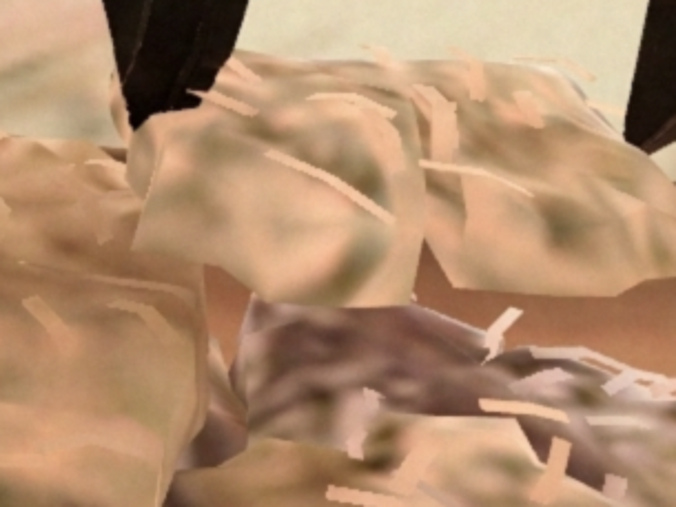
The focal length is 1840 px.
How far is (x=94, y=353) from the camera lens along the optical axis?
234mm

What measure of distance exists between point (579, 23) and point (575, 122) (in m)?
0.102

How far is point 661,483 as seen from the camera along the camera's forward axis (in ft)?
0.850

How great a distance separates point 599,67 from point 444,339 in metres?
0.100

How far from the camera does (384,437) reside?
0.250m

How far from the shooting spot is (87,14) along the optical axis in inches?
13.03

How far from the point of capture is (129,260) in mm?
260

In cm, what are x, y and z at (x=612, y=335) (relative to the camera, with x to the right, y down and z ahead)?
(4.6, 1.4, 31.6)

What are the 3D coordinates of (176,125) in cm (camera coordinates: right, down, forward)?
(-2.0, -1.6, 23.2)

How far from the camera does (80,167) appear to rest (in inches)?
11.18

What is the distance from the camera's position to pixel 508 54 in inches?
13.94

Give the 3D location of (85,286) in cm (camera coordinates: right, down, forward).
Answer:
(-3.4, 0.5, 24.9)

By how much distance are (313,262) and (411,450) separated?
3.9 centimetres

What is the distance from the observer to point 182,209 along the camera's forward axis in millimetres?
224

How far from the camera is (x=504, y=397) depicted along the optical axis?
0.267 metres
